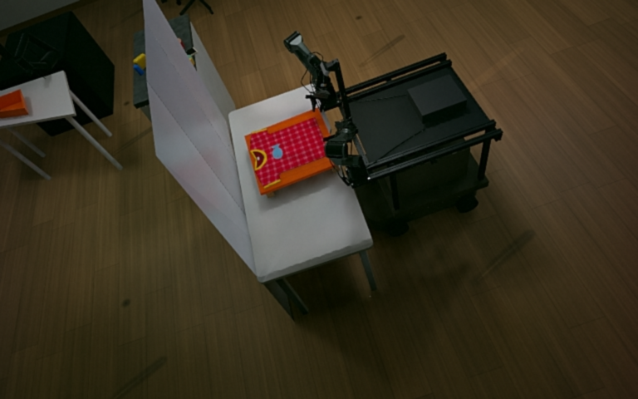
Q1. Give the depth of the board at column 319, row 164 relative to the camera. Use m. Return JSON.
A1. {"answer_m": 2.30}

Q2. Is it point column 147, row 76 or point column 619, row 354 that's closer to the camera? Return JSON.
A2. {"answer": "point column 147, row 76"}

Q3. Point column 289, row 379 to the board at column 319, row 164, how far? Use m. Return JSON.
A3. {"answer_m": 1.32}

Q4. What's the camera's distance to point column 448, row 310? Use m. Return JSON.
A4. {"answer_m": 2.56}

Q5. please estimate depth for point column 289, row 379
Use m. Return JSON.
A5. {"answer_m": 2.55}

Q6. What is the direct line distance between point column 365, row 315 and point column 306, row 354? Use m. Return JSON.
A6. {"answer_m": 0.44}

